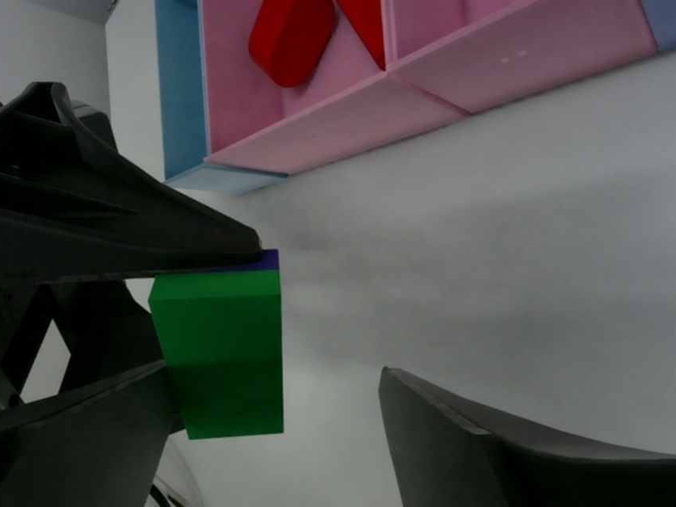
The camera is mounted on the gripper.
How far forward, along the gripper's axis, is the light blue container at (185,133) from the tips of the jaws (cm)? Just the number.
26.0
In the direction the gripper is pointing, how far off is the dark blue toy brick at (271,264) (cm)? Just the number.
0.6
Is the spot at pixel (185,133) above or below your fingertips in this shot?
above
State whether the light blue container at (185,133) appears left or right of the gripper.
left
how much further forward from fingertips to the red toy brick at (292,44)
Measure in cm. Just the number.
21.7
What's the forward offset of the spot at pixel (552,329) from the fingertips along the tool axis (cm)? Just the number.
5.2
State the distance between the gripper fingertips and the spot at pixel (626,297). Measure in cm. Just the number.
15.2
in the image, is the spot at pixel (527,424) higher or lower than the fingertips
lower
